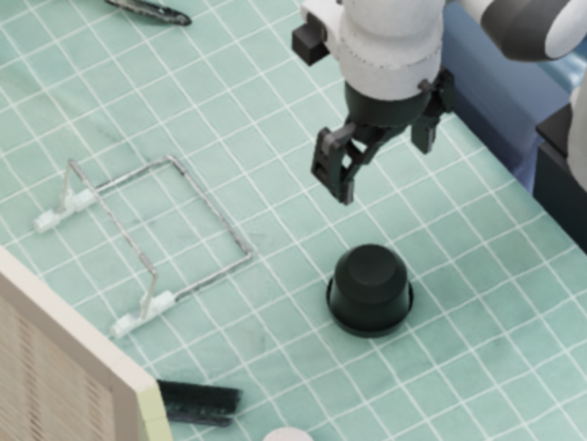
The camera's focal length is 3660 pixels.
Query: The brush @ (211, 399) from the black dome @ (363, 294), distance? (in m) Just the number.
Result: 0.17
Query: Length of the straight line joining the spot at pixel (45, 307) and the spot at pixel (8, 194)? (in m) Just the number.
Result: 1.21
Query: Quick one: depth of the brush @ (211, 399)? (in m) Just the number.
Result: 3.42
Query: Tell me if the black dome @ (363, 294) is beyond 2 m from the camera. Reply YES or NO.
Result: YES
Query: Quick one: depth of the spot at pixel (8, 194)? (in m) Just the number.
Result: 3.58
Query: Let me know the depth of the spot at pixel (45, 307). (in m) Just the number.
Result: 2.38
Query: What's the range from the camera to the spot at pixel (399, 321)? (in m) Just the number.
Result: 3.49
